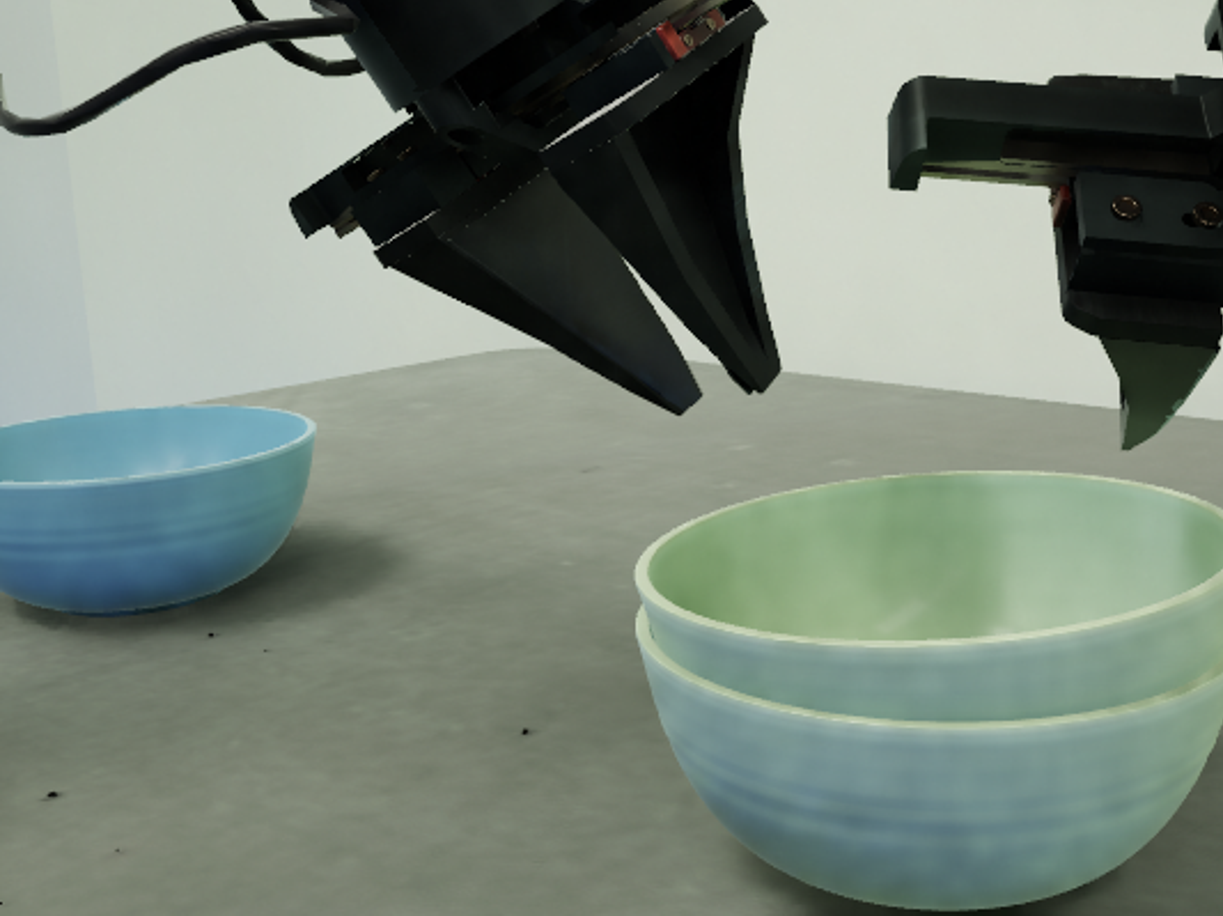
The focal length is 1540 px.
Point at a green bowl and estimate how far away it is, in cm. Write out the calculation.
Location: (944, 850)
Opposite edges: (674, 757), (1204, 763)
Size in the image = sqrt((1204 - 674)^2 + (763 - 757)^2) = 530 px
Actual size ≈ 10.7 cm
Distance from the camera = focal length * actual size / size in the image = 1540 * 10.7 / 530 = 31.1 cm
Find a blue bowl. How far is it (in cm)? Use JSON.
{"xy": [207, 474], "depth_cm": 50.5}
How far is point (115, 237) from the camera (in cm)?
151.5
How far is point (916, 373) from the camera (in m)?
0.943
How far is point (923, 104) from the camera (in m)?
0.260
